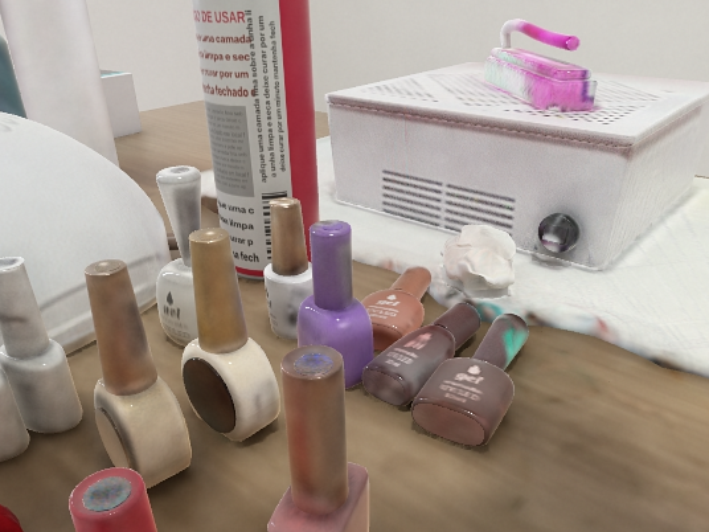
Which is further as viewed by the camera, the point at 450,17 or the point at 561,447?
the point at 450,17

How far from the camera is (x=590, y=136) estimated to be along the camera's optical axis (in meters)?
0.325

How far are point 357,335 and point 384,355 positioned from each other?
0.050ft

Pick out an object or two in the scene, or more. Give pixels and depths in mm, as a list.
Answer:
- cream polish bottle (152,447): 206 mm
- crumpled tissue (462,254): 327 mm

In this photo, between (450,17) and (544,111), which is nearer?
(544,111)

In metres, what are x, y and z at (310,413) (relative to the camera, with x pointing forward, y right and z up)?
(0.140, -0.010, -0.034)

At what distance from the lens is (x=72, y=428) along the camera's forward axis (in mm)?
246

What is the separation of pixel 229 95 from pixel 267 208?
0.061 meters

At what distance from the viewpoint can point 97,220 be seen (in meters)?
0.309

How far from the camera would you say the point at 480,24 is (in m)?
1.141

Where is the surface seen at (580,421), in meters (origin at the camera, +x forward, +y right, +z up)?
(0.244, 0.090, -0.062)

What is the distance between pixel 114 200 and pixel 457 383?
0.660 ft

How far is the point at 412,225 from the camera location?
42.0 centimetres

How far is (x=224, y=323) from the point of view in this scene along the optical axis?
22.1 cm

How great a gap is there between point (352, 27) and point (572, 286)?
1126 millimetres

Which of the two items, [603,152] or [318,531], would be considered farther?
[603,152]

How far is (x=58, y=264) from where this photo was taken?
28.7 centimetres

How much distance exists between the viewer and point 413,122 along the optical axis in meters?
0.395
